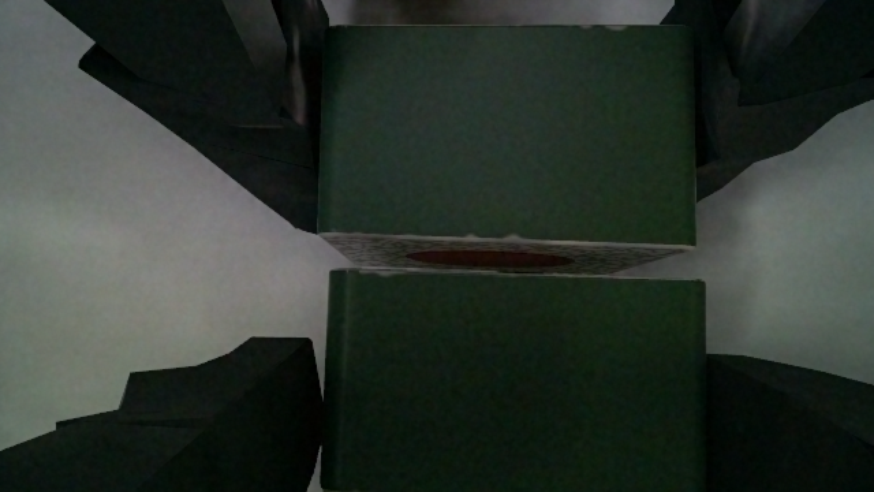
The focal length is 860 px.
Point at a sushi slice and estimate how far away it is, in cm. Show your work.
Position in the image: (410, 157)
Edge pixels: (319, 149), (695, 149)
Apparent span = 695 - 319 = 376 px
Physical span ≈ 3.6 cm
Depth = focal length × physical span / apparent span = 860 × 3.6 / 376 = 8.2 cm
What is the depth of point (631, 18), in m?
0.12
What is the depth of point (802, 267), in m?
0.12
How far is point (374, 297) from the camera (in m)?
0.08
